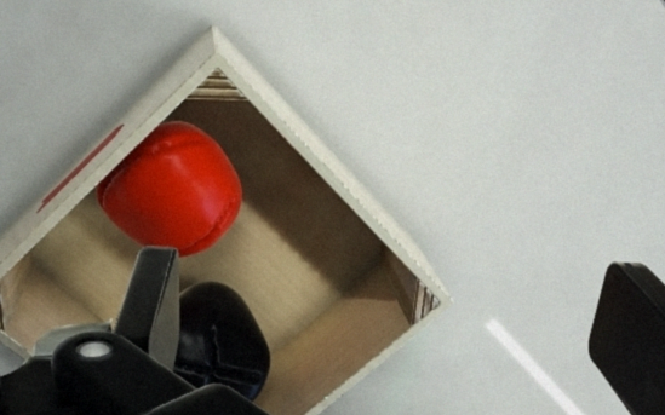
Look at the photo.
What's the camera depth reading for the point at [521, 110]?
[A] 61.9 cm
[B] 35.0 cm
B
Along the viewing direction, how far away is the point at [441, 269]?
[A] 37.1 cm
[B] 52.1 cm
A
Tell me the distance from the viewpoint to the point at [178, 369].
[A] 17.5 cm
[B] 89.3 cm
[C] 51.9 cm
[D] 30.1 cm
D
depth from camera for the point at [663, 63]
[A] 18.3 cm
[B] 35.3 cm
B
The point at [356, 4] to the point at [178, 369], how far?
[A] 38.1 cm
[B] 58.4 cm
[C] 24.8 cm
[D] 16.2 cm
D
